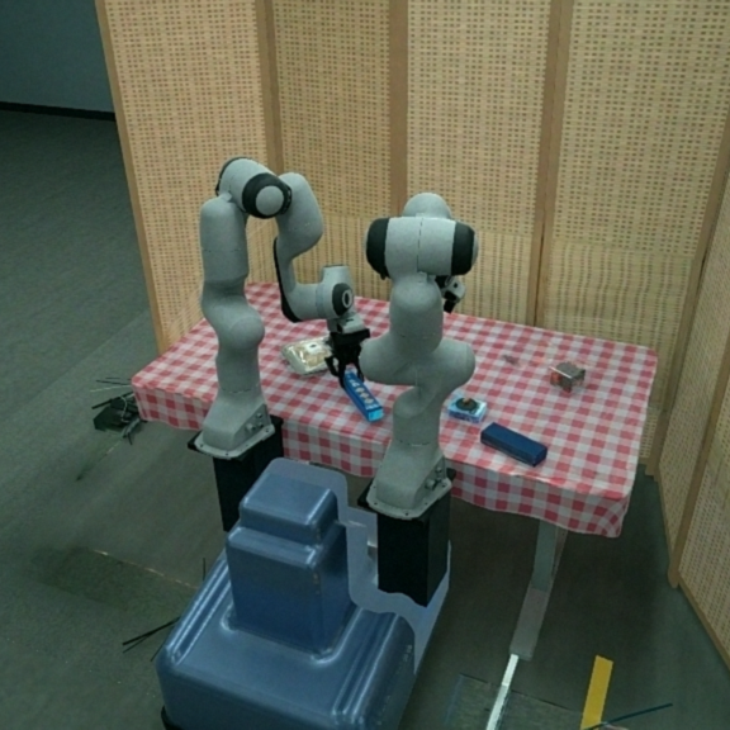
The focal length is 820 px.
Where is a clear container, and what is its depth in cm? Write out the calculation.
Position in the image: (578, 373)
Endpoints: (548, 385), (596, 363)
Apparent size = sqrt((596 - 548)^2 + (385 - 363)^2) = 53 px
Physical size: about 14.6 cm
Distance from the camera = focal length * physical size / apparent size = 820 * 14.6 / 53 = 225.9 cm
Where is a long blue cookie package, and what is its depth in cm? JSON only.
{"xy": [368, 401], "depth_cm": 221.2}
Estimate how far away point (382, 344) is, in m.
1.767
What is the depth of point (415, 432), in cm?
186.9
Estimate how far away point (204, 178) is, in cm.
308.9
